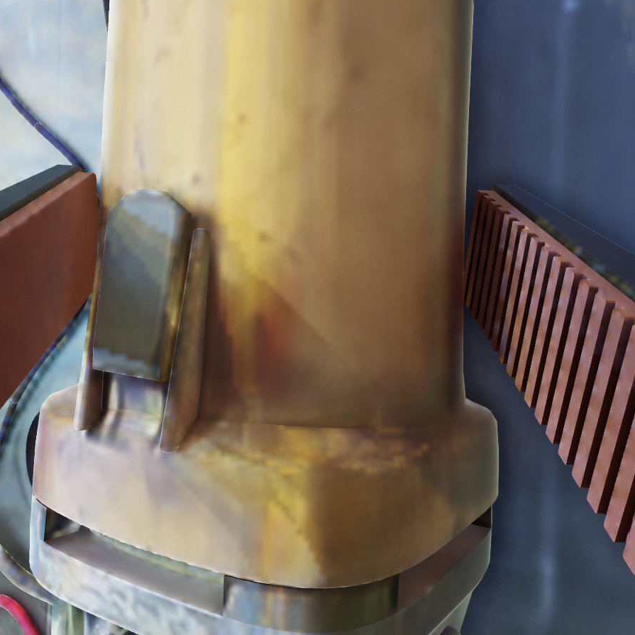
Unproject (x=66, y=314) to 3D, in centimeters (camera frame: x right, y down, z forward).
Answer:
(-4.1, 0.0, 10.1)

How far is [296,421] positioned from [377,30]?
59 mm

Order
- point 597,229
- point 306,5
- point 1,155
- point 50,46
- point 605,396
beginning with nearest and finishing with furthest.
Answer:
point 605,396, point 306,5, point 597,229, point 50,46, point 1,155

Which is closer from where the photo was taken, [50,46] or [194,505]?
[194,505]

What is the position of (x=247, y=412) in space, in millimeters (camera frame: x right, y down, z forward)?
(-10, 13, 90)

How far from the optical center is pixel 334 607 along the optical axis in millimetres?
84

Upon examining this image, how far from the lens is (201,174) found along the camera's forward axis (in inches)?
3.59

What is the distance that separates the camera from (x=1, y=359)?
0.258 feet

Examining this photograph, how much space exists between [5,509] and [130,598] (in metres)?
0.194

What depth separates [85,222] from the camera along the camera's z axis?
0.108 m

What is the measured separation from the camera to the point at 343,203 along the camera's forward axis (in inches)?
3.64

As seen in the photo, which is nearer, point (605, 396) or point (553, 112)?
point (605, 396)

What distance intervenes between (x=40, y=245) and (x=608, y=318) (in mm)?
74

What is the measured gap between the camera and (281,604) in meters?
0.084

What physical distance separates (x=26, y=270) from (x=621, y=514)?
77 millimetres

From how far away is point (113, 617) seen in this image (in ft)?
0.314

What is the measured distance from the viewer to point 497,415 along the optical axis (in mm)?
140

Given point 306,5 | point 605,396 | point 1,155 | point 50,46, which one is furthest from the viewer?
point 1,155

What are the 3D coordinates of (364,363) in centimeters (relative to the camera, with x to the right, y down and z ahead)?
(0.7, 0.7, 9.4)

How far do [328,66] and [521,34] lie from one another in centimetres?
6.4

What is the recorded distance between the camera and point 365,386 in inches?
3.73

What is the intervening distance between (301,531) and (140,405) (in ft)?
0.102

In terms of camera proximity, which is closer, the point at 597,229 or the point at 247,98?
the point at 247,98
